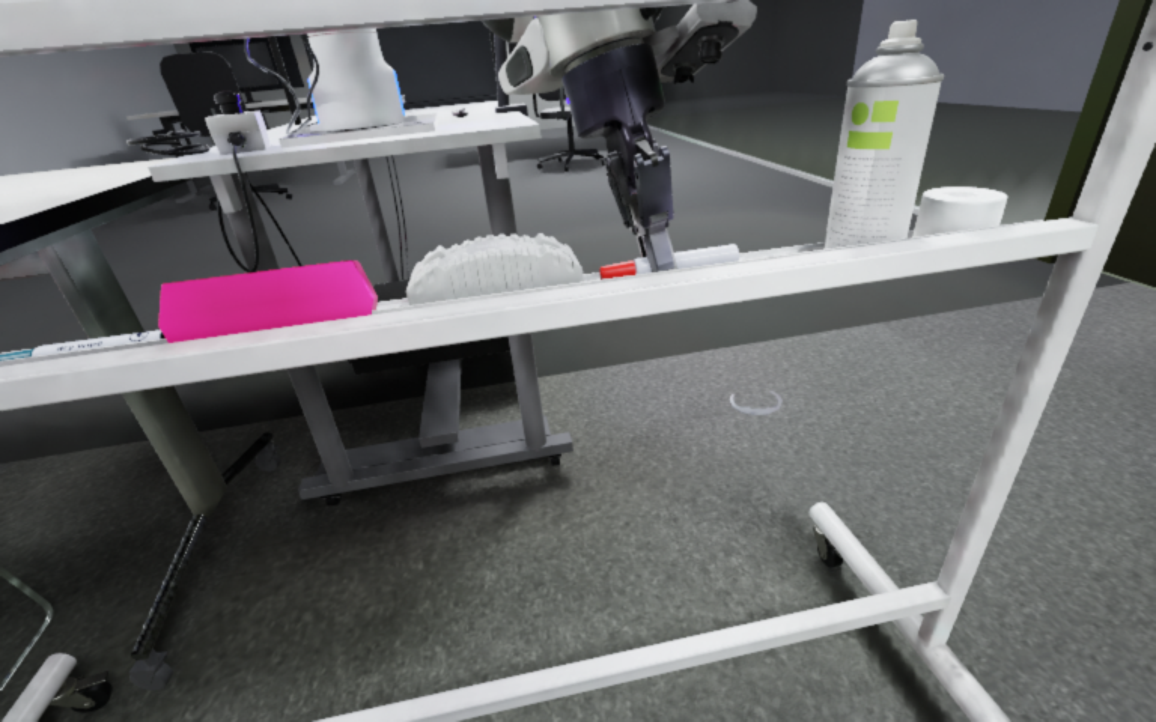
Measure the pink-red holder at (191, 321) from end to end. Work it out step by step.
Actual size ≈ 14.9 cm
Edge pixels: (159, 314), (373, 287)
Size in the image = √((373 - 159)² + (314 - 287)²) = 216 px
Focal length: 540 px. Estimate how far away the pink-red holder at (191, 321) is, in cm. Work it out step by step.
Distance = focal length × actual size / size in the image = 540 × 14.9 / 216 = 37.2 cm
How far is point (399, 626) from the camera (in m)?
0.937
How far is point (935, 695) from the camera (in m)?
0.770
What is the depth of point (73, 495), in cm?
132.9
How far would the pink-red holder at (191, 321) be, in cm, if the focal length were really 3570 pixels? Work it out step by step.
Distance = focal length × actual size / size in the image = 3570 × 14.9 / 216 = 246.3 cm
